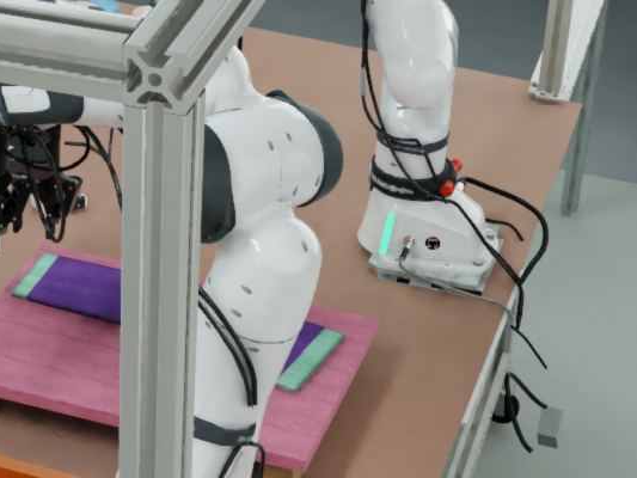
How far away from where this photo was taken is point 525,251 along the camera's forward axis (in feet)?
10.613

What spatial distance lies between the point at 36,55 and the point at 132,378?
223 mm

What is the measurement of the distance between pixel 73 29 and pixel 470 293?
1954mm

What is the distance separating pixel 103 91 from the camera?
1178mm

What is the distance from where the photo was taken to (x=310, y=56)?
379.3 centimetres

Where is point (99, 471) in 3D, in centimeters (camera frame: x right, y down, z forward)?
(-29.2, 31.0, 266.4)

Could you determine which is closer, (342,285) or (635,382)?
(342,285)

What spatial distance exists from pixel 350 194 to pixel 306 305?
1350 mm

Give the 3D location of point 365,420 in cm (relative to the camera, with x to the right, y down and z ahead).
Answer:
(6.5, 25.4, 280.8)

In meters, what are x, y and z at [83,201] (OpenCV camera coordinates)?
(-0.382, -0.061, 3.237)

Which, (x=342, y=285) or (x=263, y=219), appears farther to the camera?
(x=342, y=285)

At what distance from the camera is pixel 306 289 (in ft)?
6.543

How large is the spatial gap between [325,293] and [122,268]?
6.069 feet

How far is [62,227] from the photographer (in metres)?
2.333

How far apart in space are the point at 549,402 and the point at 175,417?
2.950 metres

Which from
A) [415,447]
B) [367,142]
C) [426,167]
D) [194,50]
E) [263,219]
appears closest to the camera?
[194,50]

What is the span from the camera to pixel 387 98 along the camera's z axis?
3088mm

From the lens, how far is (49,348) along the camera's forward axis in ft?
9.068

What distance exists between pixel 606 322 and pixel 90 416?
202.8 cm

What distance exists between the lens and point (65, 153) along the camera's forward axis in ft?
11.158

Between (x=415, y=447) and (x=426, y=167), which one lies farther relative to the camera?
(x=426, y=167)

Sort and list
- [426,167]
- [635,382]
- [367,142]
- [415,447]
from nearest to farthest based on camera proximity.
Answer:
1. [415,447]
2. [426,167]
3. [367,142]
4. [635,382]

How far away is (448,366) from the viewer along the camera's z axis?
2.938m
